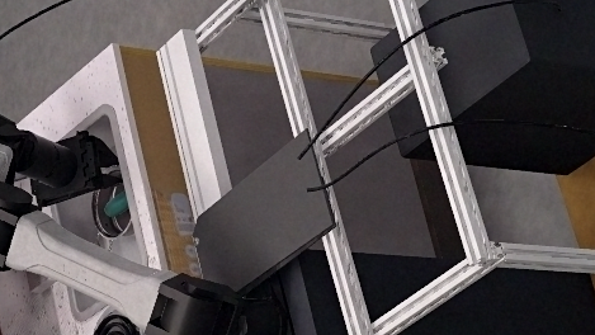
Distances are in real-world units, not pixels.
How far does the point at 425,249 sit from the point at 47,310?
55.6cm

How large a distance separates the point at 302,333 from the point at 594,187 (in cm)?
54.0

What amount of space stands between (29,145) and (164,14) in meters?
1.10

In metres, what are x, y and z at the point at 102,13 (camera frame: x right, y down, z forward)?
(-0.362, -0.285, 4.167)

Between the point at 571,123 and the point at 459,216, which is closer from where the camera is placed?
the point at 459,216

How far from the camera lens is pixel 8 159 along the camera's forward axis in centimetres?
284.8

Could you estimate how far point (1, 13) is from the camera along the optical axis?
443.4cm

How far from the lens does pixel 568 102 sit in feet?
9.10

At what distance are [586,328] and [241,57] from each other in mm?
1117

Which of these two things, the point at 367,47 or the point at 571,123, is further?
the point at 367,47

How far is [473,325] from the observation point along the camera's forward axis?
2768mm

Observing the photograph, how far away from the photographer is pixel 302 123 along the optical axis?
2.62m

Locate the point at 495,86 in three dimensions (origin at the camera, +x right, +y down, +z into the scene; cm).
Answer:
(23.6, -9.6, 268.2)

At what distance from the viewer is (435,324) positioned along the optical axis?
272.7cm

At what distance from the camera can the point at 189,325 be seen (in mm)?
2573

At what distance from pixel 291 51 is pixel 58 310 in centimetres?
63.8

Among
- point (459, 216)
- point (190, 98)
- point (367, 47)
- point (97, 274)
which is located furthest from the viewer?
point (367, 47)

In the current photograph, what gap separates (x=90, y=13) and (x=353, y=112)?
1690mm

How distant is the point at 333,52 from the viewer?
3.65m

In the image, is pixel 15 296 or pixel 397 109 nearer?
pixel 397 109

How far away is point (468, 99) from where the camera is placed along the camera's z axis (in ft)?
8.91

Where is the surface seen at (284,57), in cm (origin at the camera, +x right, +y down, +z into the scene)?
(-1.5, -13.0, 265.8)

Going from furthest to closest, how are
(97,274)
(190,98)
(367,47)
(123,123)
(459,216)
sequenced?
(367,47) > (123,123) > (190,98) > (97,274) > (459,216)
